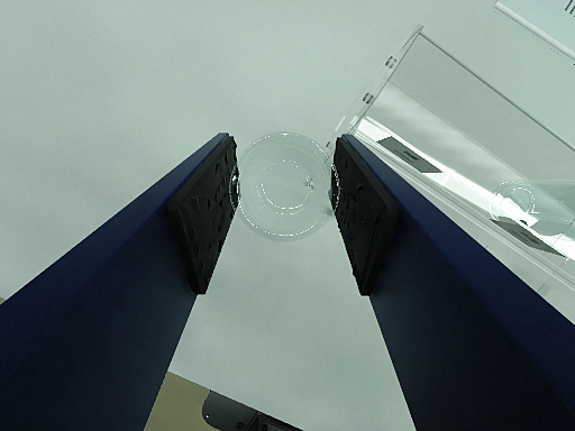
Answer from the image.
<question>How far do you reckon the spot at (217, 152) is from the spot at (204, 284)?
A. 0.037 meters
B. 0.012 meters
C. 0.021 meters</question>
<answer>A</answer>
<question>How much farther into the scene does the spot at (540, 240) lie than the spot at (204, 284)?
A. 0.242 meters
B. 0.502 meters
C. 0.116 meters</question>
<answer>C</answer>
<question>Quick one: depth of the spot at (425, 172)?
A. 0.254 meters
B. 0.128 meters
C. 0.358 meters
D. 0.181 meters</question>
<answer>D</answer>
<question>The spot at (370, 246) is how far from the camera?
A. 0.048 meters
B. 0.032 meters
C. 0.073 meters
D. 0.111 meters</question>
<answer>A</answer>
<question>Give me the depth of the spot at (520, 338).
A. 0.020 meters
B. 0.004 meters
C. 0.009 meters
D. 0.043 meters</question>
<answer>A</answer>
